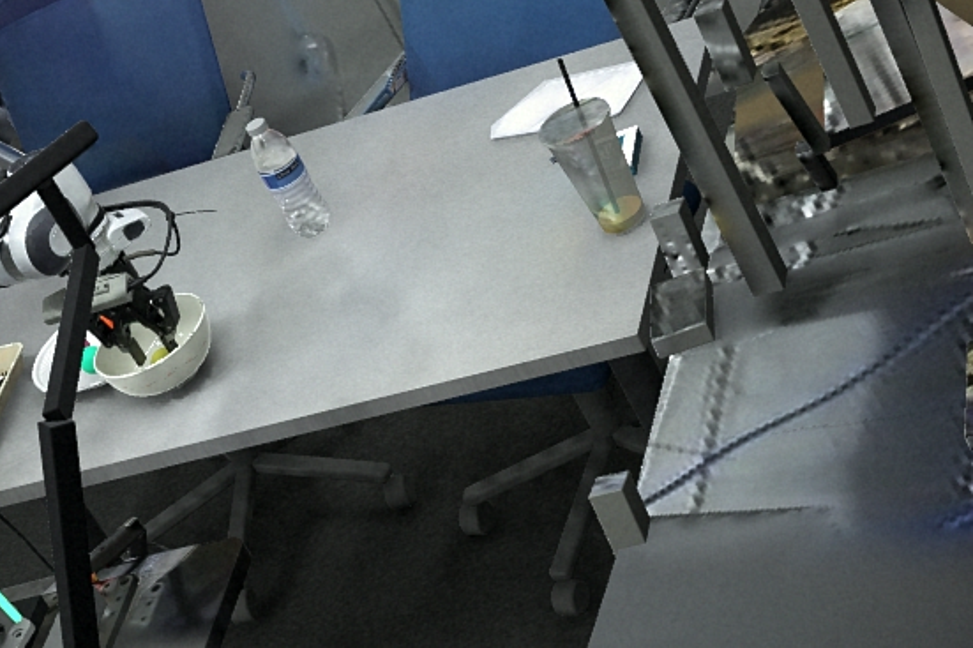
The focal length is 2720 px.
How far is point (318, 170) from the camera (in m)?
4.093
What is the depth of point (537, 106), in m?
3.925
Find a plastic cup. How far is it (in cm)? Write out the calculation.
Pixel: (610, 202)
Endpoints: (561, 167), (615, 128)
Apparent span = sqrt((615 - 561)**2 + (167 - 128)**2) = 67 px
Real span ~ 8.5 cm
Depth = focal length * real span / apparent span = 2720 * 8.5 / 67 = 345.1 cm
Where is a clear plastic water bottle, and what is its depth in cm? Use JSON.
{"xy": [285, 172], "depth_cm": 386.4}
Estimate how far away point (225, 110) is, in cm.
465.8
